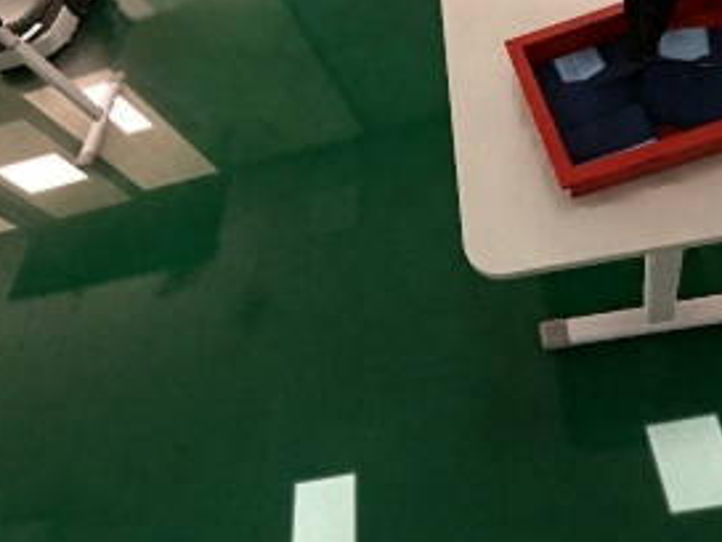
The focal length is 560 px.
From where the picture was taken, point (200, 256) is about 1.94 m away.
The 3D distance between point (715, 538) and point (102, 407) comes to 1.56 m.
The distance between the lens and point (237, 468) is 1.59 m.
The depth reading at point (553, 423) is 1.31 m.
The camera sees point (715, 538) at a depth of 1.12 m.
